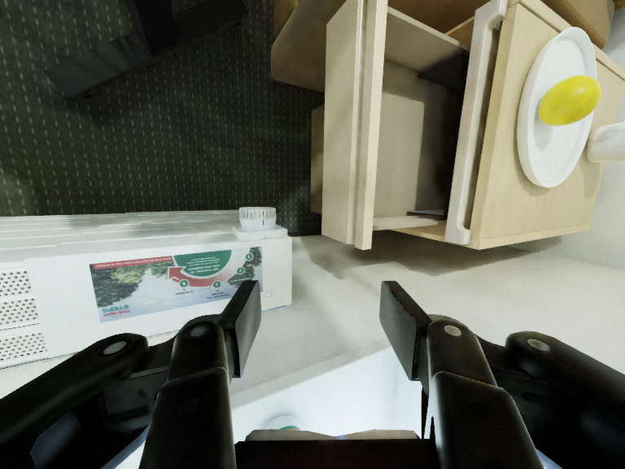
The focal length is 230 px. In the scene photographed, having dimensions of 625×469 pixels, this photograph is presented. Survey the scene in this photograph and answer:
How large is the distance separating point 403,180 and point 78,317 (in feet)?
1.95

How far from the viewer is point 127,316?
29.4 cm

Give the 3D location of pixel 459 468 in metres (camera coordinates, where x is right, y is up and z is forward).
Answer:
(0.019, -0.030, 0.029)

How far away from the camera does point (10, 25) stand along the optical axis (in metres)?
0.58

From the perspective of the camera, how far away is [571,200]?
22.14 inches

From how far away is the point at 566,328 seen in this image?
356mm

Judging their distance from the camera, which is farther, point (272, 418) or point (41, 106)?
point (41, 106)

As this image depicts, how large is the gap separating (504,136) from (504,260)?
457 mm

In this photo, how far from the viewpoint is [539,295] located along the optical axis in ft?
1.53

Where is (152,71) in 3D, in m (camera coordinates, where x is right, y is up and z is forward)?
(-0.499, 0.509, 0.722)

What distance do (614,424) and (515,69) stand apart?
50.7 centimetres

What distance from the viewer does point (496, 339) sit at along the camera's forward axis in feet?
1.07

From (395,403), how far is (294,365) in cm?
15.9

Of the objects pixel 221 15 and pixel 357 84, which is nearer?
pixel 357 84

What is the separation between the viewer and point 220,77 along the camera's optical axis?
807 mm

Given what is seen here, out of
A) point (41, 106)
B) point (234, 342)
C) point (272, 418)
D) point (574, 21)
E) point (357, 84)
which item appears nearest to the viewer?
point (234, 342)

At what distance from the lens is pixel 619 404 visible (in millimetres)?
43
